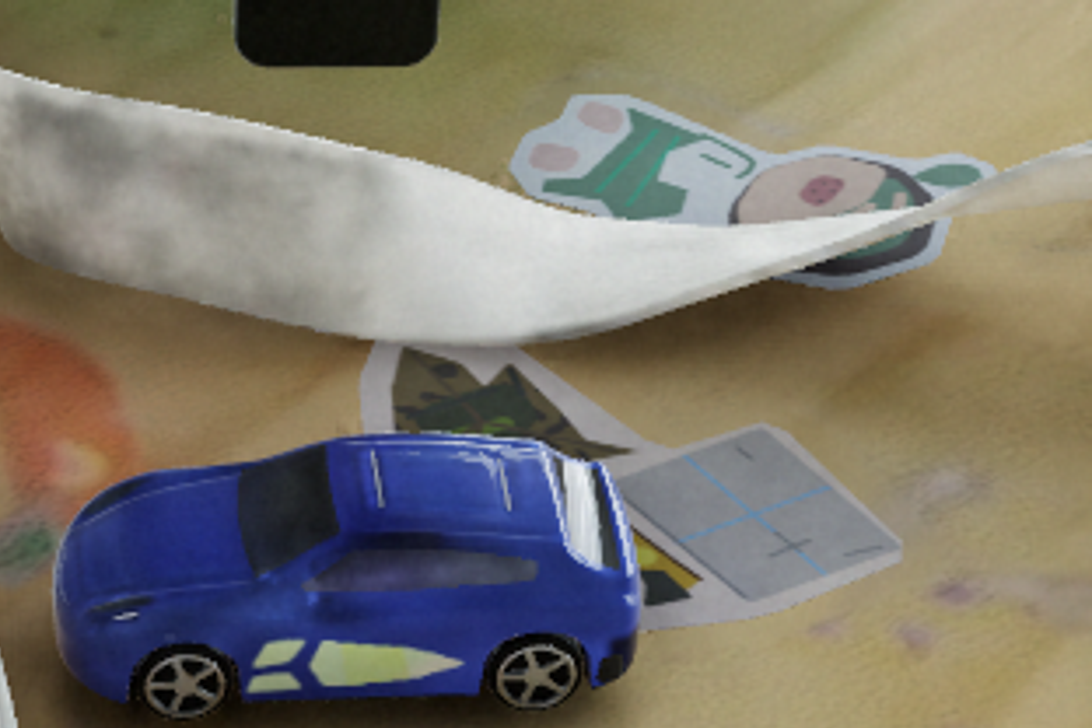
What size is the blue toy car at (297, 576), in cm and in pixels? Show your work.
True size ≈ 6.9 cm
Opposite edges: (52, 582), (636, 569)
Apparent size = √((636 - 52)² + (582 - 569)²) = 584 px
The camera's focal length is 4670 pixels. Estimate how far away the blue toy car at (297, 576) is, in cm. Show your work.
Depth = focal length × true size / apparent size = 4670 × 6.9 / 584 = 55.2 cm
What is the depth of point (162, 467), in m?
0.589
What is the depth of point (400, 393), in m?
0.603
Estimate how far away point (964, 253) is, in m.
0.632
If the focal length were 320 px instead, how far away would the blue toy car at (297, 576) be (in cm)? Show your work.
Depth = focal length × true size / apparent size = 320 × 6.9 / 584 = 3.8 cm
